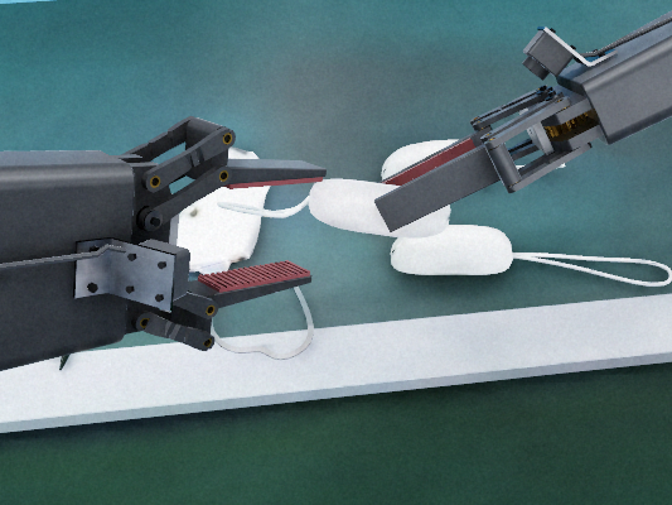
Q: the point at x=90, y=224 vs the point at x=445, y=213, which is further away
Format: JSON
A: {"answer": "point at x=445, y=213"}
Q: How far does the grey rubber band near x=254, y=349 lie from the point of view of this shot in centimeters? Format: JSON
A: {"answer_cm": 61.7}
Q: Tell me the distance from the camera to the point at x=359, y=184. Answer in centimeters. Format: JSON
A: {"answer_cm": 55.1}
